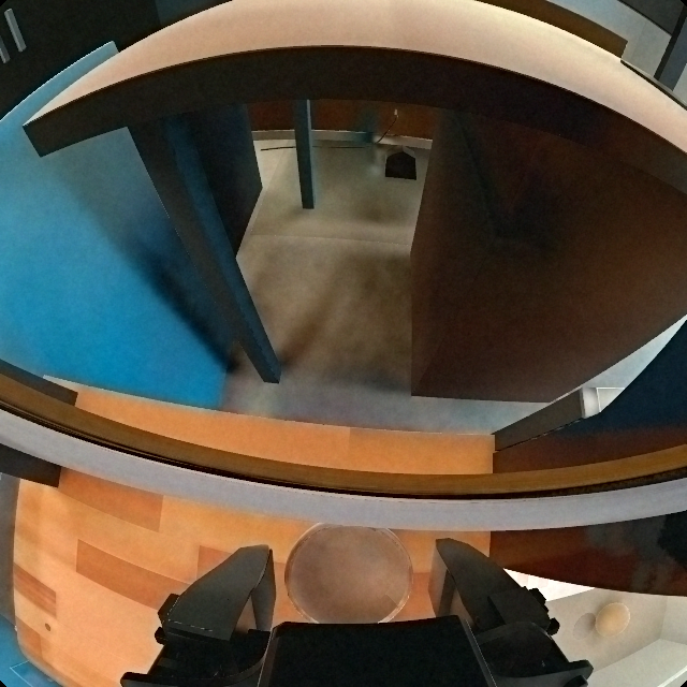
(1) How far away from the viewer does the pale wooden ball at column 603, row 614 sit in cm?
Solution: roughly 18.5 centimeters
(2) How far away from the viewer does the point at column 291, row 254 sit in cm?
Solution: roughly 95.8 centimeters
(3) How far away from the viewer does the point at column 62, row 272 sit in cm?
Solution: roughly 28.6 centimeters
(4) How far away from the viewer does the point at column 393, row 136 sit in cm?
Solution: roughly 120.6 centimeters
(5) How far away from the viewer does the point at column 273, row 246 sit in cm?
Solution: roughly 97.3 centimeters
